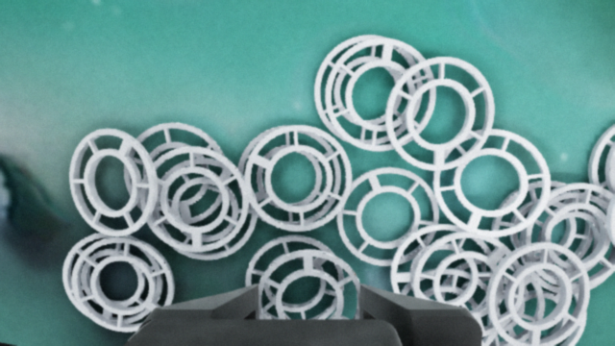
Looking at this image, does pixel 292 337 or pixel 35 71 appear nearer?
pixel 292 337

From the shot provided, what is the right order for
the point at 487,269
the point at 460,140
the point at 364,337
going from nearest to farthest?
the point at 364,337, the point at 460,140, the point at 487,269

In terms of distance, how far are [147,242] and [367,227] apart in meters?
0.117

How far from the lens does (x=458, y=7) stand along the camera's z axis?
0.168m

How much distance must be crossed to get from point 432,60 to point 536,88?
60 millimetres

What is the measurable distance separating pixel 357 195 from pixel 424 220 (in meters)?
0.037

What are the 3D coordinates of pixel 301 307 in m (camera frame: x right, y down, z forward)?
(-0.003, 0.072, 0.189)

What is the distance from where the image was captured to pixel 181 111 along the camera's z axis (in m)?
0.176

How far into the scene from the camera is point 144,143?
179mm

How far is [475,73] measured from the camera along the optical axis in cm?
16.2

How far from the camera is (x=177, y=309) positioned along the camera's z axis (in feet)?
0.329

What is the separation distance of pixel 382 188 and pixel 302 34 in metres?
0.086

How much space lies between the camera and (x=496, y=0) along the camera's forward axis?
168mm

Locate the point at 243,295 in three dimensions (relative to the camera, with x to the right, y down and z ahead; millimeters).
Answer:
(-25, 47, 135)

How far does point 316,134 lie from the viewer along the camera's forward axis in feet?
0.554

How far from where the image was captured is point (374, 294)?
13.8cm

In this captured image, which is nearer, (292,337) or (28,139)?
(292,337)

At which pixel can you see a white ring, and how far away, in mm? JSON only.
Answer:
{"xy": [352, 276], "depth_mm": 167}
